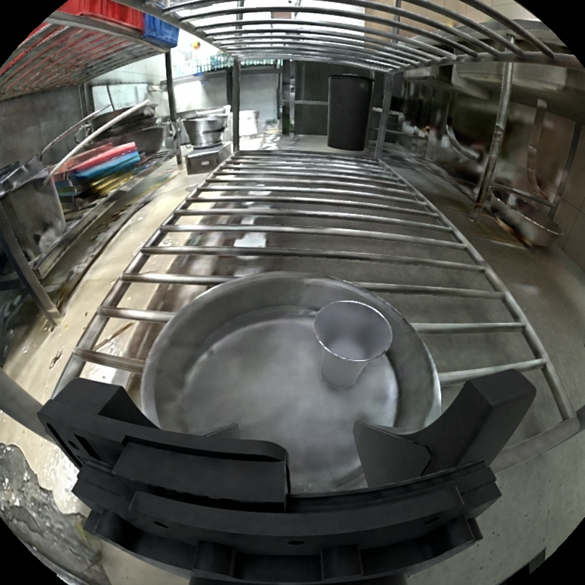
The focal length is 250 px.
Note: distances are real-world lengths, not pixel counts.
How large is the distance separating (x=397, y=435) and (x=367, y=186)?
0.748m

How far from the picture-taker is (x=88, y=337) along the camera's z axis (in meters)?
0.263

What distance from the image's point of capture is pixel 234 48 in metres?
0.583

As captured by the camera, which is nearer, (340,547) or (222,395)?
(340,547)

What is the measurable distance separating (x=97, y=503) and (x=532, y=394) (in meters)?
0.095

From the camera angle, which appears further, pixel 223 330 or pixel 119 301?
pixel 119 301

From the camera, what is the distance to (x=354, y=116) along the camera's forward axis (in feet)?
4.842

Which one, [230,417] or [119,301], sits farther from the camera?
[119,301]

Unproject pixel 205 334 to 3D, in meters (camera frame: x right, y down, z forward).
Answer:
(-0.095, 0.045, 0.262)

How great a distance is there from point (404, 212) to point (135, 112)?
108.8 cm

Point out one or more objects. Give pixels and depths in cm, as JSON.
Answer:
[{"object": "tall black container", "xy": [356, 103], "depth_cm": 140.6}, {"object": "small steel cup", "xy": [358, 324], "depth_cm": 22.1}, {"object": "steel drying rack", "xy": [87, 338], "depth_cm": 26.0}]

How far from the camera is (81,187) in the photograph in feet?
1.689

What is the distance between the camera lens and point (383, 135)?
3.171ft

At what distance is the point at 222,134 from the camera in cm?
116.4

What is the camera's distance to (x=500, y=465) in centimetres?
14.8

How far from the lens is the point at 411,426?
175 mm

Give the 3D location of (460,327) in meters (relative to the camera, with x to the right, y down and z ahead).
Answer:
(0.229, 0.047, 0.293)

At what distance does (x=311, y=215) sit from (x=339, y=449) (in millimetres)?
450
